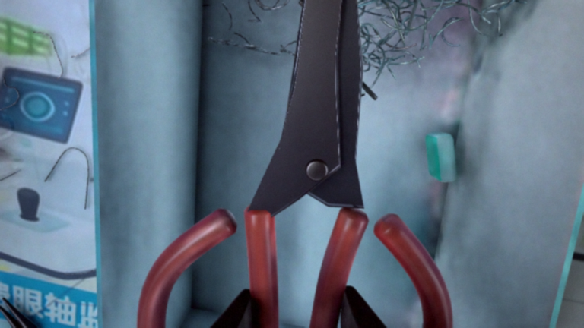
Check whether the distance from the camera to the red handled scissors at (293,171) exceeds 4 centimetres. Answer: Yes
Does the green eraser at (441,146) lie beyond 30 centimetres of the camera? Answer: No
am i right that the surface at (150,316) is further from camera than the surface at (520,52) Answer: No
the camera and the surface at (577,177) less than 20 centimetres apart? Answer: Yes
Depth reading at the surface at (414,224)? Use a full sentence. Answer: The surface at (414,224) is at a depth of 22.3 centimetres.
